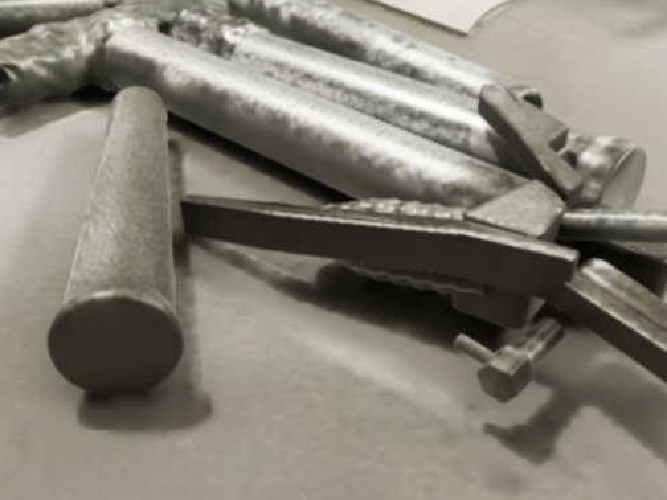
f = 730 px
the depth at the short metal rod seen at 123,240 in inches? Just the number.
6.6
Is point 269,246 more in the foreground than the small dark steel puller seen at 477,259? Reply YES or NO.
NO
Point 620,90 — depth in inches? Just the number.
12.1
